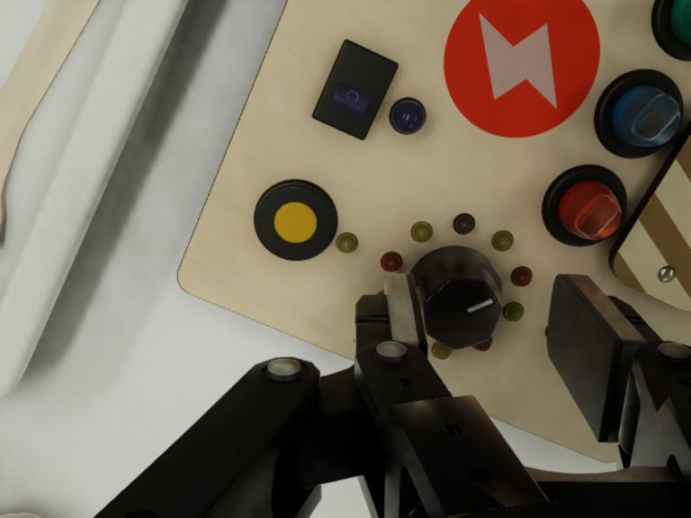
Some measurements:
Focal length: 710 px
The camera sees the white tray at (x=114, y=69) at a depth of 17.9 cm.
Out of the spot at pixel (x=657, y=365) and the spot at pixel (x=587, y=46), the one further from the camera is the spot at pixel (x=587, y=46).
From the lens, the spot at pixel (x=105, y=39) is about 20.1 cm away.
The depth of the spot at pixel (x=291, y=240) is 19.5 cm.
From the viewpoint of this photo, the spot at pixel (x=549, y=246) is 19.8 cm away.
